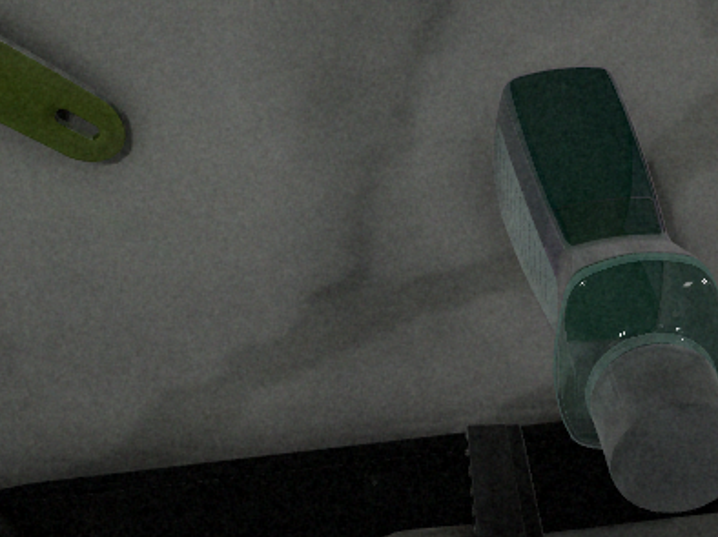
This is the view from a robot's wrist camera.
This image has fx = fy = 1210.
For the spot at pixel (281, 383) and the bottle located at (649, 290), whose distance to the camera is larger? Return JSON. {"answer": "spot at pixel (281, 383)"}
How far does the camera sit from the spot at pixel (139, 408) (meters)? Round it. Return JSON. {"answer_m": 0.35}
I'm wondering how far the bottle located at (649, 290) is from the spot at pixel (301, 501). Report lengths in meters. Round it. Return JSON. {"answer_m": 0.17}
